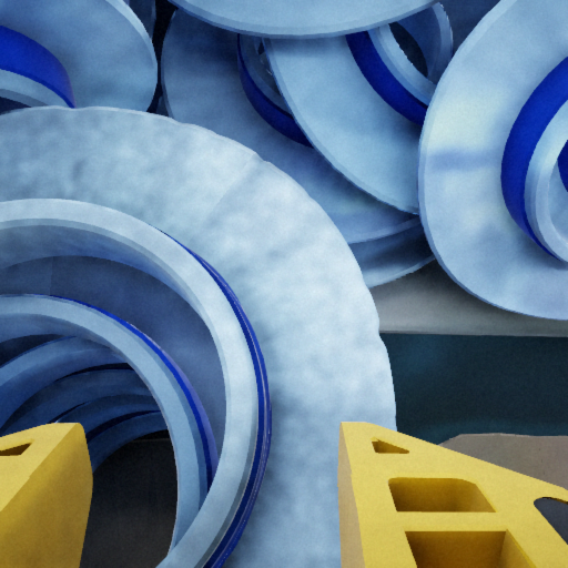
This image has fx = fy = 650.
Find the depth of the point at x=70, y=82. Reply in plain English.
The picture puts the point at x=70, y=82 at a depth of 199 mm.

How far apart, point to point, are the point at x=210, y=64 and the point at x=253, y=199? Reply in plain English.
The Euclidean distance from the point at x=210, y=64 to the point at x=253, y=199 measures 128 mm.

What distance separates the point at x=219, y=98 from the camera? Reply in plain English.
Seen from the camera, the point at x=219, y=98 lies at a depth of 240 mm.

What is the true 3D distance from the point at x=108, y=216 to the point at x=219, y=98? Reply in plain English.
The vector from the point at x=108, y=216 to the point at x=219, y=98 has a length of 136 mm.

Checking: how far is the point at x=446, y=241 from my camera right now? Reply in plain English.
The camera depth at the point at x=446, y=241 is 205 mm.

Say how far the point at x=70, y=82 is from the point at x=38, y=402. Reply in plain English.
The straight-line distance between the point at x=70, y=82 and the point at x=38, y=402 is 97 mm.

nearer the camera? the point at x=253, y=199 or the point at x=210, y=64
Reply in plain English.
Looking at the point at x=253, y=199 and the point at x=210, y=64, what sits nearer the lens is the point at x=253, y=199.

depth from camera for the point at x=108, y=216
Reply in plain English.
The distance between the lens and the point at x=108, y=216 is 116 mm.

